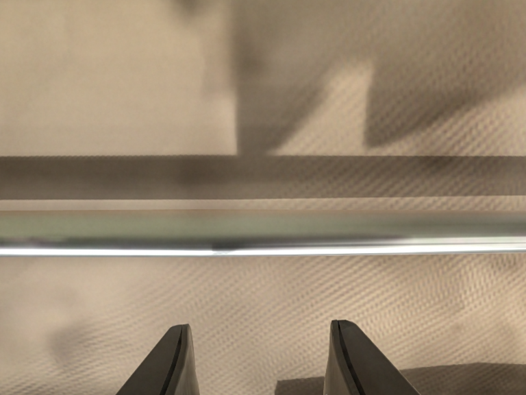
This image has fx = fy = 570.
What is the vertical displacement of the spot at (197, 72) from the gripper axis in the tool frame? It's 4cm up.
Determine the left-right offset of the spot at (195, 5) from the fingertips. Estimate: 1cm left.
How far across, left or right, is the spot at (426, 381) from the jaws? Close to 5cm right.
2.8cm forward along the gripper axis — would that still leave it short of the spot at (426, 381)? (yes/no) yes
The spot at (197, 72): how far in front of the fingers, along the direction the hand points? Close to 4cm.
What is the lateral distance, with direction, from the gripper tips to the spot at (197, 72)? Estimate: 1cm left.
